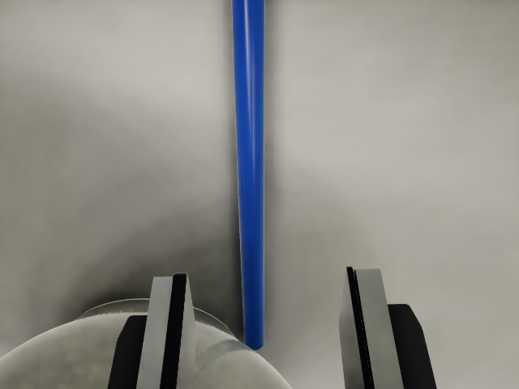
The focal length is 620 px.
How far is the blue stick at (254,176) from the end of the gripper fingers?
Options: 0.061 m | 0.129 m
0.061 m
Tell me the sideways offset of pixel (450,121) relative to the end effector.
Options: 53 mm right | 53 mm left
53 mm right
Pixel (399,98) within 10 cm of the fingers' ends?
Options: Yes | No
Yes
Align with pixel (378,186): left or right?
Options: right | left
right
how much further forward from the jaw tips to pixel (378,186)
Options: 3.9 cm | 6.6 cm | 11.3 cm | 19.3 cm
6.6 cm
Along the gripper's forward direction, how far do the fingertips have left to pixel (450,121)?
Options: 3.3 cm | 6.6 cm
6.6 cm
